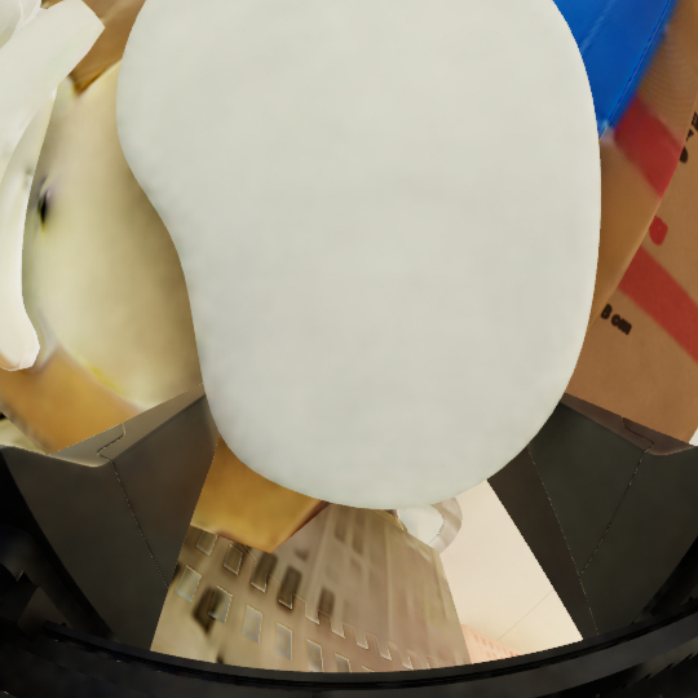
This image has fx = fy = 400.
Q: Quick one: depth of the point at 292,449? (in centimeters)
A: Approx. 8.4 cm.
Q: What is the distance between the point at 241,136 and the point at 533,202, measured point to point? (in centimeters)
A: Approx. 6.2 cm.
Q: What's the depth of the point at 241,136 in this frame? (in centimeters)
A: Approx. 7.2 cm.
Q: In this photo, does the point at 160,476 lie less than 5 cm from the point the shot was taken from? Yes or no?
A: No.
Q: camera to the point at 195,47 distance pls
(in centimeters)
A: Approx. 6.8 cm.
